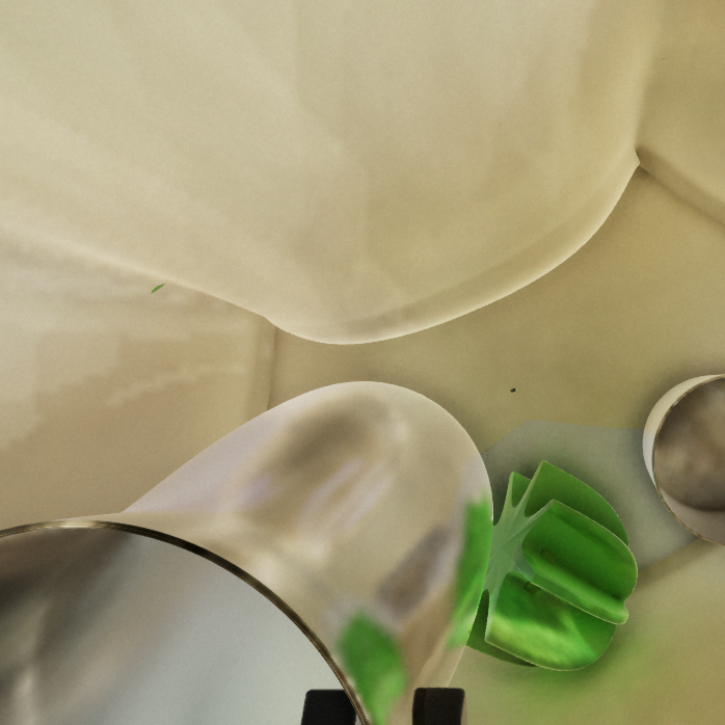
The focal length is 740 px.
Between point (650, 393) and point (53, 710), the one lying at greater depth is point (650, 393).
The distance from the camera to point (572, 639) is 22.0 cm.
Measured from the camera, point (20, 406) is 17.2 cm away.
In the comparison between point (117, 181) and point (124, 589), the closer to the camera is point (117, 181).
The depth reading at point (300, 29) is 7.0 cm.
